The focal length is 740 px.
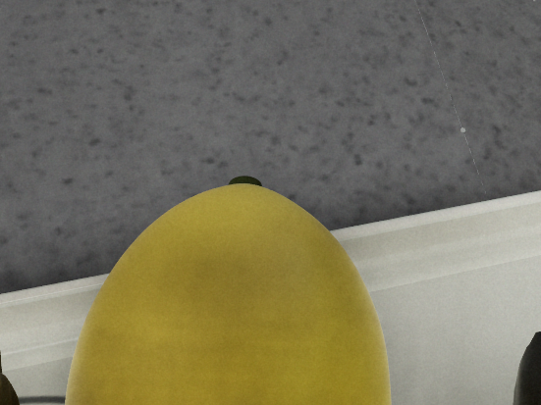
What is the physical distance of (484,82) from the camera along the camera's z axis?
0.772 feet

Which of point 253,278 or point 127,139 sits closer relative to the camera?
point 253,278

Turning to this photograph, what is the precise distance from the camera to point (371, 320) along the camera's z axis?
5.55 inches

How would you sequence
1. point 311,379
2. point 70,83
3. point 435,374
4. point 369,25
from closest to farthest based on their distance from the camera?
point 311,379 → point 435,374 → point 70,83 → point 369,25

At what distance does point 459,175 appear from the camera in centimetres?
22.0

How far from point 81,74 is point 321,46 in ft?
0.241

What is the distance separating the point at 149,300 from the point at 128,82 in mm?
102

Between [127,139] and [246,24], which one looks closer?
[127,139]

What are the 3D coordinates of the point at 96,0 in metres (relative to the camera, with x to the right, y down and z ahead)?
(-0.052, -0.061, 0.224)

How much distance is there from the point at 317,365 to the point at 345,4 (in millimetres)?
148

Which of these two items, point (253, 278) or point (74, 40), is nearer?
point (253, 278)

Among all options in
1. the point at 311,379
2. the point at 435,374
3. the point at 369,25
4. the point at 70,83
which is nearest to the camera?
the point at 311,379

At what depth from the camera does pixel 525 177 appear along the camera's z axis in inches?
8.79

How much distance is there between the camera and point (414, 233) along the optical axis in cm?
19.5

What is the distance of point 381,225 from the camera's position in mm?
190

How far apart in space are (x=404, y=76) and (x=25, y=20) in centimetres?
11.5

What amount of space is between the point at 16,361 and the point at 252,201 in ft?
0.241

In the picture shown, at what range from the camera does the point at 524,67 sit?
241 mm

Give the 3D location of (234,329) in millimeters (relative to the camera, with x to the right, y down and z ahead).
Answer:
(-6, 21, 123)

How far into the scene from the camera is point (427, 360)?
0.191 m

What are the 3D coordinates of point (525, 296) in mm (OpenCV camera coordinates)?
(70, 26, 203)

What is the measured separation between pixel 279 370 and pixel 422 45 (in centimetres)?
14.8

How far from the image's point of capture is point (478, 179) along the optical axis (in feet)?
0.723
